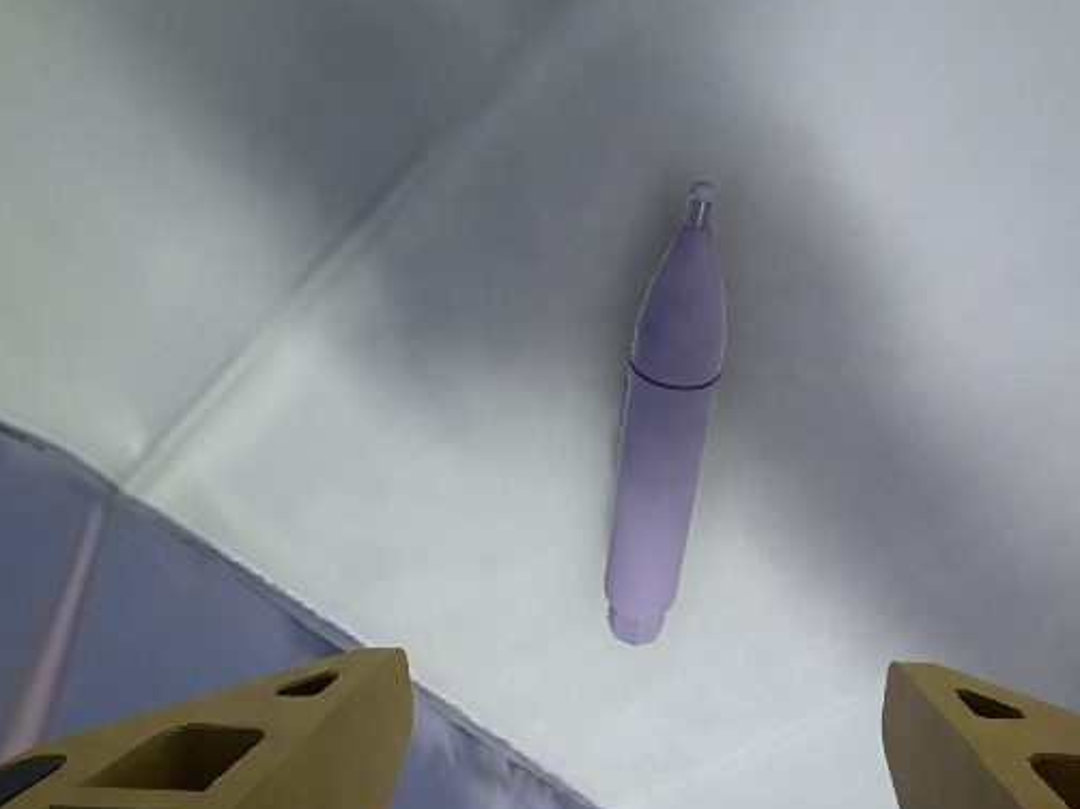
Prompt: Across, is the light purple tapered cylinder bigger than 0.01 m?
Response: yep

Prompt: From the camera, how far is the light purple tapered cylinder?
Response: 0.177 m

